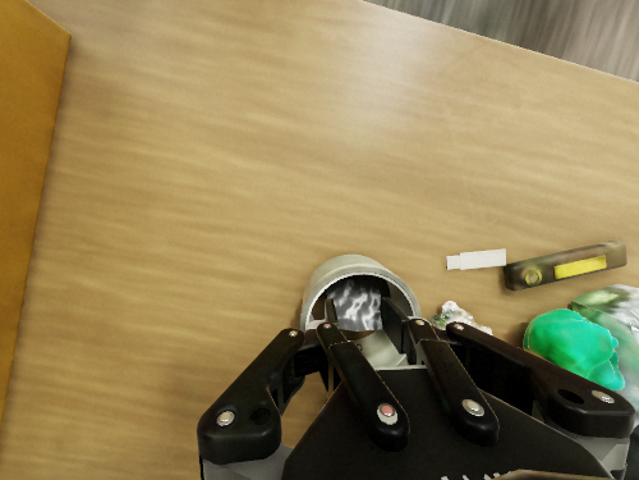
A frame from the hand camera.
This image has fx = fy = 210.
* **distance from camera to the memory stick at <497, 260> (cm):** 19.3
* **measured distance the surface at <58, 51> to the memory stick at <497, 260> (cm):** 40.0
* **the surface at <58, 51> distance from lens (cm):** 16.2
* **depth gap the grey tape roll at <332, 272> vs the surface at <272, 407> (cm):** 7.9
